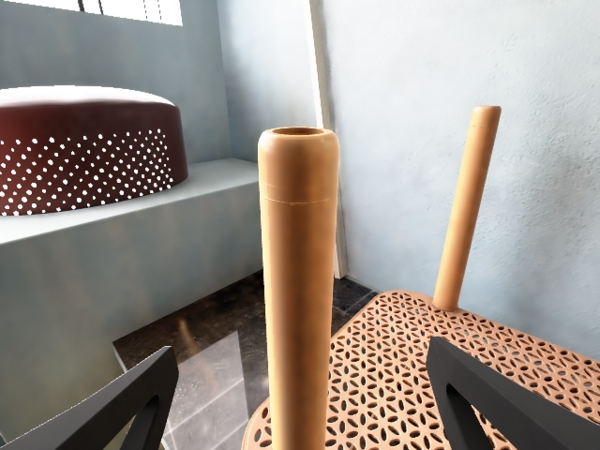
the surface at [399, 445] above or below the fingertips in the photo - below
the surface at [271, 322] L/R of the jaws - left
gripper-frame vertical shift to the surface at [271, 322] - down by 3cm
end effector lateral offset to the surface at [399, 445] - right by 11cm
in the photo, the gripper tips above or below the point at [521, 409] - above
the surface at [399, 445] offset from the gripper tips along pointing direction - 14cm
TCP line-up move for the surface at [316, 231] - right by 1cm / up by 3cm
